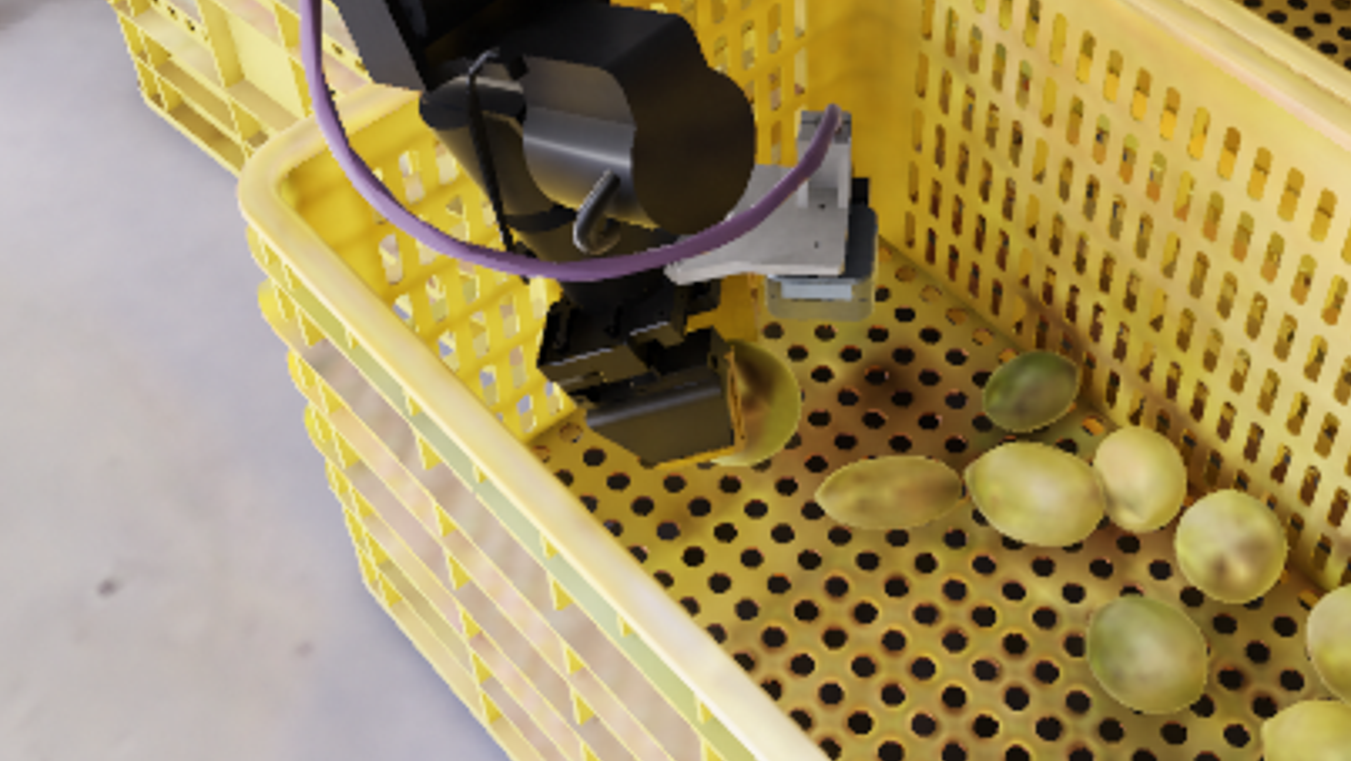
**is the fruit at (x=1158, y=645) over 3 cm wide**
Yes.

**Where along the depth axis is the fruit at (x=1158, y=645), counting from the camera?**
79.8 cm.

